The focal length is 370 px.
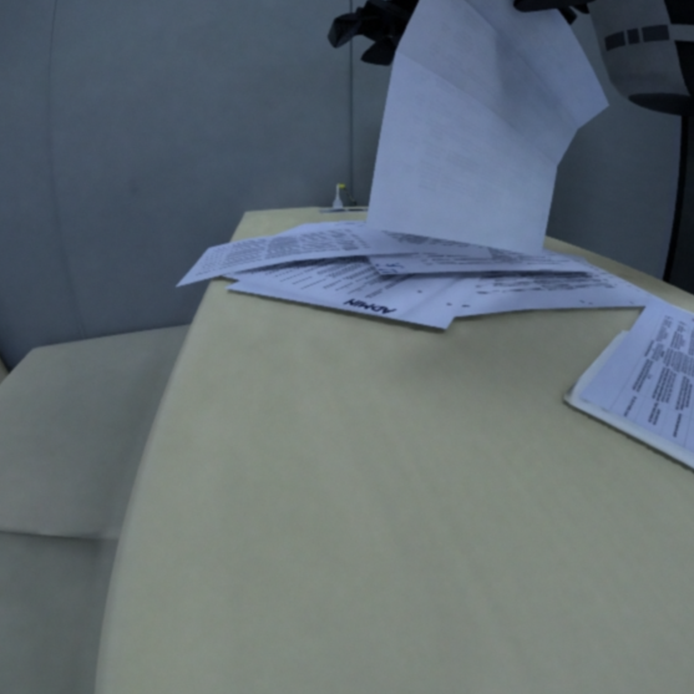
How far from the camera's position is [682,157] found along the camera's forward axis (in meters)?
0.430

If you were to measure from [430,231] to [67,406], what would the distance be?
857 millimetres

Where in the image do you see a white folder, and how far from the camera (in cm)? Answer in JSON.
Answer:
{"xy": [626, 426], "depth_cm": 14.8}

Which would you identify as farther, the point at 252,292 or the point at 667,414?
the point at 252,292

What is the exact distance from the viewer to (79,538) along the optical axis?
405 mm

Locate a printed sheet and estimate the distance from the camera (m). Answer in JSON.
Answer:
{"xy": [329, 243], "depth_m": 0.455}

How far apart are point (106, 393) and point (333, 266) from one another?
2.213ft

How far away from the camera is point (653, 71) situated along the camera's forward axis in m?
0.279

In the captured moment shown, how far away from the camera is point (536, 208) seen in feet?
1.051

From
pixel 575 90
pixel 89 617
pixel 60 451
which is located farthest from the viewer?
pixel 60 451

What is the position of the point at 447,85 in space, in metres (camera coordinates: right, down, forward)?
(0.062, -0.162, 0.186)

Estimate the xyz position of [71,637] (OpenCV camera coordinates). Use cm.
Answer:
(-33.6, 35.9, 26.8)

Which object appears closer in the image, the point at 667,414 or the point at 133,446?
the point at 667,414

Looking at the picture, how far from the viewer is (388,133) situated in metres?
0.176

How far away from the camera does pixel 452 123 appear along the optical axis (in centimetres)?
20.2

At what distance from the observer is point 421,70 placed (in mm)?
170

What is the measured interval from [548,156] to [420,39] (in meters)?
0.223

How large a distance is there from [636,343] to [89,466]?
0.773 m

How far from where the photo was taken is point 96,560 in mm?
380
